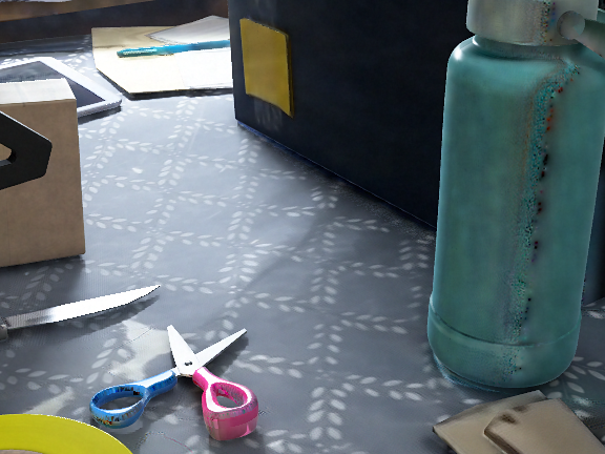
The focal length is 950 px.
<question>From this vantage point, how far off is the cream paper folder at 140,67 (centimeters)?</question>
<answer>About 107.0 centimeters from the camera.</answer>
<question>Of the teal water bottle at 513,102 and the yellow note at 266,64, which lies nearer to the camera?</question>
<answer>That would be the teal water bottle.</answer>
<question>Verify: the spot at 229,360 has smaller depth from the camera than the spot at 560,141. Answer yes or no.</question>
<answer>No</answer>
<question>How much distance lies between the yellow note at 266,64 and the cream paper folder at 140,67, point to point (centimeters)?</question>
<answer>Roughly 24.6 centimeters in a straight line.</answer>
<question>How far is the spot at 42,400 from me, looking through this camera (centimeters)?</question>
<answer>Depth: 56.0 centimeters.</answer>
